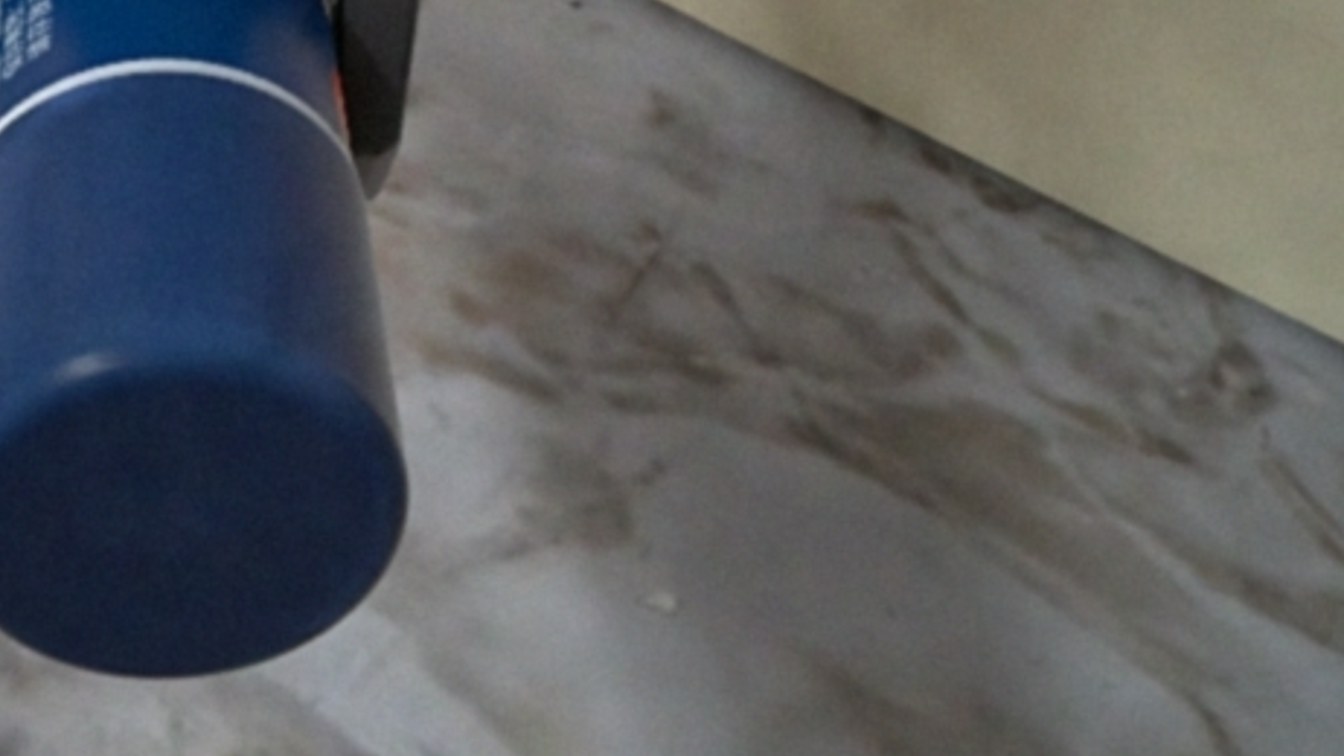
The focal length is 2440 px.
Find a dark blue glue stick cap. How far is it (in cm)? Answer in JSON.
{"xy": [132, 364], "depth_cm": 12.5}
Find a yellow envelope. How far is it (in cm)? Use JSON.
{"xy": [1313, 135], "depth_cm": 30.7}
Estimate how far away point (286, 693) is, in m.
0.265
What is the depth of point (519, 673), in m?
0.268
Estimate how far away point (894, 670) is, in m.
0.269
